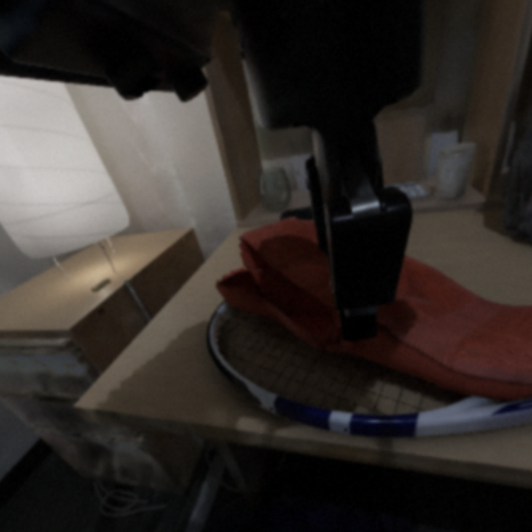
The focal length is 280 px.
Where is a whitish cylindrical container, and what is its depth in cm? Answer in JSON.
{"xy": [449, 179], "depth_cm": 62.0}
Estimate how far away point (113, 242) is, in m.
1.031
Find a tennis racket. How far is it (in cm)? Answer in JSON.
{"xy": [481, 414], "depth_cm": 21.7}
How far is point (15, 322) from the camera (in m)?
0.626
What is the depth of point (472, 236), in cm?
51.0
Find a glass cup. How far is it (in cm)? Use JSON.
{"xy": [281, 193], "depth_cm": 74.7}
